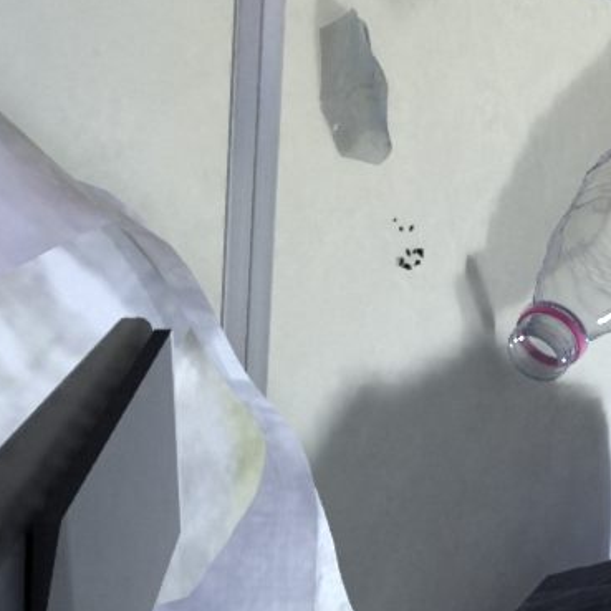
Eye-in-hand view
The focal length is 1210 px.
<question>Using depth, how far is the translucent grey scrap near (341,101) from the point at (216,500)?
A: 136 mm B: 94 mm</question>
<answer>A</answer>
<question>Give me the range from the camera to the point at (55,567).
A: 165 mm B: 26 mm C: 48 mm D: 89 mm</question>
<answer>D</answer>
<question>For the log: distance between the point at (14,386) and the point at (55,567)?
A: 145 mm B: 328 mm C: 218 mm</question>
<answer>C</answer>
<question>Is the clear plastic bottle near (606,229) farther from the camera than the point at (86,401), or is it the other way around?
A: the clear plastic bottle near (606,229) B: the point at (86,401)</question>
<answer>A</answer>
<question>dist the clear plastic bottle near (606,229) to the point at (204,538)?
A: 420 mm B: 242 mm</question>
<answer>B</answer>
